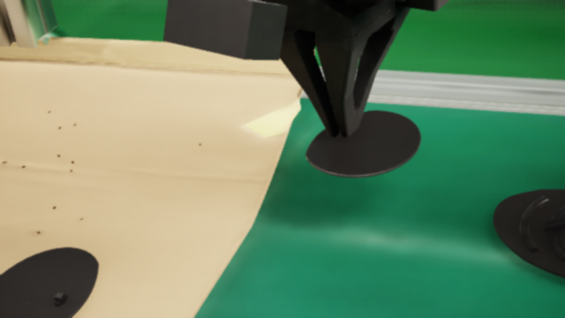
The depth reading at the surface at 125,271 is 0.374 m.
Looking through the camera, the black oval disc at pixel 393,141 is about 0.391 m away.
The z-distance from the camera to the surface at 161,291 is 0.359 m.
